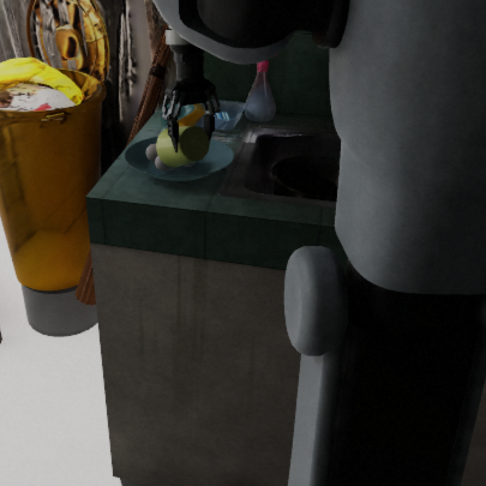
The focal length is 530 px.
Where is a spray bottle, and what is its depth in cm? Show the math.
Location: (258, 106)
Edge pixels: (260, 72), (260, 120)
Span in pixels = 120 - 72 = 48 px
Actual span ~ 12.3 cm
Depth = focal length * actual span / span in pixels = 530 * 12.3 / 48 = 135.8 cm
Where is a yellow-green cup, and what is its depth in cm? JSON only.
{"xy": [197, 144], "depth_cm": 99.7}
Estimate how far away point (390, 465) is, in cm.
69.6
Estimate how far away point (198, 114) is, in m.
1.291
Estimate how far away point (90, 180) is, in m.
1.716
